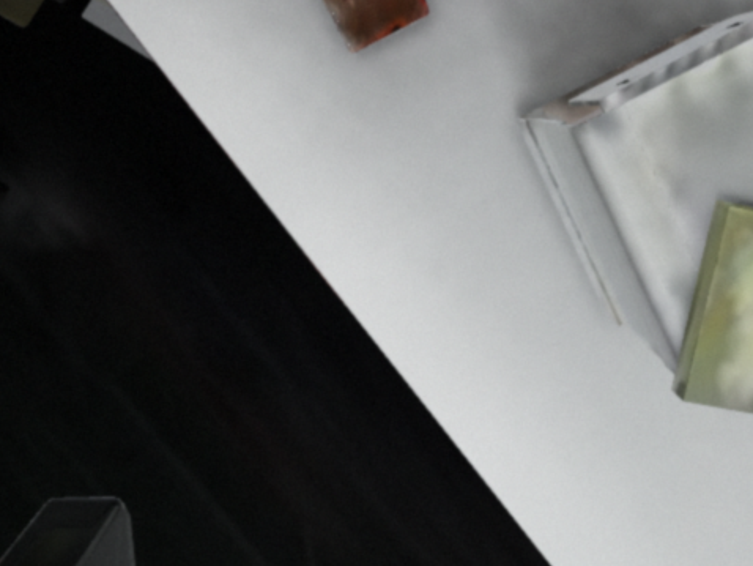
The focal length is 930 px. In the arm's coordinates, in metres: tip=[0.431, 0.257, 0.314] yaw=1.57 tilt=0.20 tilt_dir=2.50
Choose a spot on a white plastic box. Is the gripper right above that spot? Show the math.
White plastic box: at (667, 119)
Spot straight below the gripper: (391, 199)
Gap right in the picture ≈ 0.102 m
Gap up in the picture ≈ 0.043 m
Picture right, in the arm's axes = (cos(yaw), sin(yaw)) = (cos(1.57), sin(1.57)) = (0.001, 1.000)
Picture up, in the arm's axes = (-sin(yaw), cos(yaw)) = (-1.000, 0.001)
Move = gap right × picture right + gap up × picture up = 0.102 × (0.001, 1.000) + 0.043 × (-1.000, 0.001) = (-0.043, 0.102) m
Target = tip + move = (0.431, 0.257) + (-0.043, 0.102) = (0.388, 0.359) m
Distance to move = √((-0.043)² + 0.102²) = 0.111 m
Lined up (within 0.02 m)? 0.111 ≥ 0.02, so no
